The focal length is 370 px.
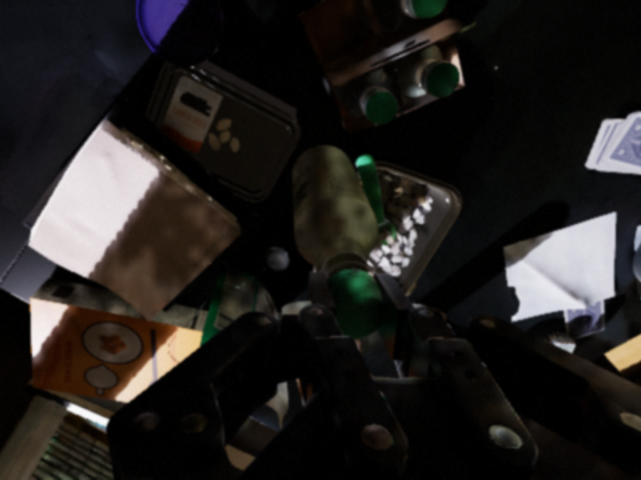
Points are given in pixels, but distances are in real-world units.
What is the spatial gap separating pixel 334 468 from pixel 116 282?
469 millimetres

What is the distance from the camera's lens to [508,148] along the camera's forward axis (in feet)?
1.635

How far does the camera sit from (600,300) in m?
0.641

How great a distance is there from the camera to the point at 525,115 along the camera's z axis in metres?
0.478

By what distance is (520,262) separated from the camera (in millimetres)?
591

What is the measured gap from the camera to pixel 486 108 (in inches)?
18.48

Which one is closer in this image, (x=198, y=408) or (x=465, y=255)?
(x=198, y=408)

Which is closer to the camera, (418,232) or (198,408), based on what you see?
(198,408)

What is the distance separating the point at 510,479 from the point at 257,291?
1.606 ft

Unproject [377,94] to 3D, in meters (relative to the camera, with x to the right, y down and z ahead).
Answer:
(0.043, -0.112, 0.290)

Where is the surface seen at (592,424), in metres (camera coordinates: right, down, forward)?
(0.065, 0.045, 0.094)

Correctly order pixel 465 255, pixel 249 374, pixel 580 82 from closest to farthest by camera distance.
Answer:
pixel 249 374 → pixel 580 82 → pixel 465 255

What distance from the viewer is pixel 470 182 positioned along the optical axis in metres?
0.519

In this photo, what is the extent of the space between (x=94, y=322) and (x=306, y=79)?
0.452 m

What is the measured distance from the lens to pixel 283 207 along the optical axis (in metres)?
0.515

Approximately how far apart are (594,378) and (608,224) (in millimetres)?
586

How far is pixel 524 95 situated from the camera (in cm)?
46.5
